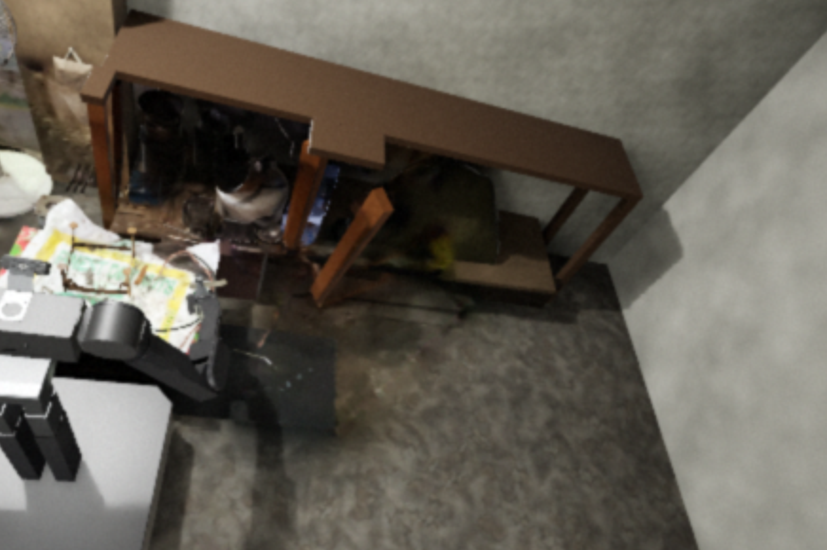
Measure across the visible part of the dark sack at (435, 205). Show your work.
Actual size ≈ 45.9 cm
Edges: (435, 159), (435, 257)
Size in the image = 257 - 159 = 98 px
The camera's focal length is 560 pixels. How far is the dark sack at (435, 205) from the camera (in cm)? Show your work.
Depth = focal length * actual size / size in the image = 560 * 45.9 / 98 = 262.3 cm
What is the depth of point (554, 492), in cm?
246.7
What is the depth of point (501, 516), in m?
2.325
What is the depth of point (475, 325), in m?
2.889
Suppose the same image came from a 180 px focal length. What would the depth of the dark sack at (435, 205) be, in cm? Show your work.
Depth = focal length * actual size / size in the image = 180 * 45.9 / 98 = 84.3 cm
